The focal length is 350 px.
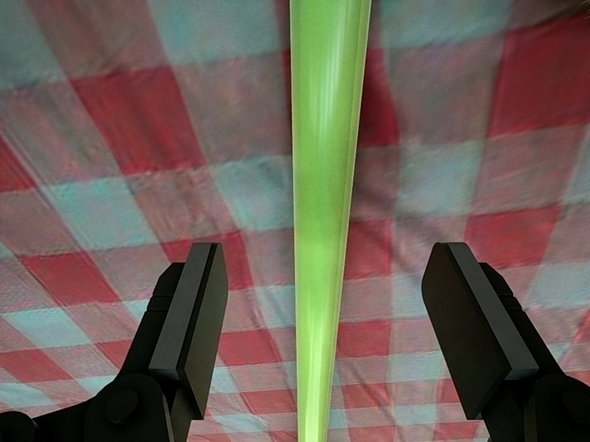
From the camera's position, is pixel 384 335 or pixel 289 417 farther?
pixel 289 417

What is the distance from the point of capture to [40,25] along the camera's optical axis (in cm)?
9.1

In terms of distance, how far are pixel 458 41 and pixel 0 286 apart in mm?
198

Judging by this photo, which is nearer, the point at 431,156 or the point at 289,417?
the point at 431,156

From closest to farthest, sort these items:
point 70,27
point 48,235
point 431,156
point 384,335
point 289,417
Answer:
point 70,27
point 431,156
point 48,235
point 384,335
point 289,417

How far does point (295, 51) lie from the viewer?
0.258 ft

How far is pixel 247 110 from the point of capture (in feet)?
0.346

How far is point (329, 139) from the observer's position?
3.43 inches

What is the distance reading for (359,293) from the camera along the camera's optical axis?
158 millimetres

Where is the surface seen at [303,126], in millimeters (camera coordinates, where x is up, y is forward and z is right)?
(23, 87, 2)

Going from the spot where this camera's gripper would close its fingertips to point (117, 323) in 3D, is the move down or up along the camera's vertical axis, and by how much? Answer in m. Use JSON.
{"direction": "down", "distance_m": 0.036}

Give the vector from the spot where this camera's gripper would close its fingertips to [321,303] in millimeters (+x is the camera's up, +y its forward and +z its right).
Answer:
(-15, 27, 1)

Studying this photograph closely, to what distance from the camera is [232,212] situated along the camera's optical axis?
0.424 ft

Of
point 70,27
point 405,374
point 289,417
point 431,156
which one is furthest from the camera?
point 289,417

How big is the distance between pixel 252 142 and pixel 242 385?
6.26 inches

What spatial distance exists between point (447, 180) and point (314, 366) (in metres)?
0.094

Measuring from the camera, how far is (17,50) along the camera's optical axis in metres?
0.095

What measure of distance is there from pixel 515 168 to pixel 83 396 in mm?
262

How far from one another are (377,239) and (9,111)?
0.421 ft

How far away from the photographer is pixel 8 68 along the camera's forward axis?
0.321 ft

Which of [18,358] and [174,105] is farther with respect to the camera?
[18,358]

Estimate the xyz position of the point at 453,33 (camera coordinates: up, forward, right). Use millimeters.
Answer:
(49, 93, 42)

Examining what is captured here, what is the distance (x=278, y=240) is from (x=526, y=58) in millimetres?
97

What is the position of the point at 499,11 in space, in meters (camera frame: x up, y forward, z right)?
(0.053, 0.089, 0.052)

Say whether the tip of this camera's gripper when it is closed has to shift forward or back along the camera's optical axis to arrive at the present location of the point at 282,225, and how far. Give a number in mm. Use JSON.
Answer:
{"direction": "forward", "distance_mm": 35}

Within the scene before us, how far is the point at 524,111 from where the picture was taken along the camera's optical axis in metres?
0.106

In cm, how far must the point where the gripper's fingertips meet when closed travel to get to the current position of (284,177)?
3.8
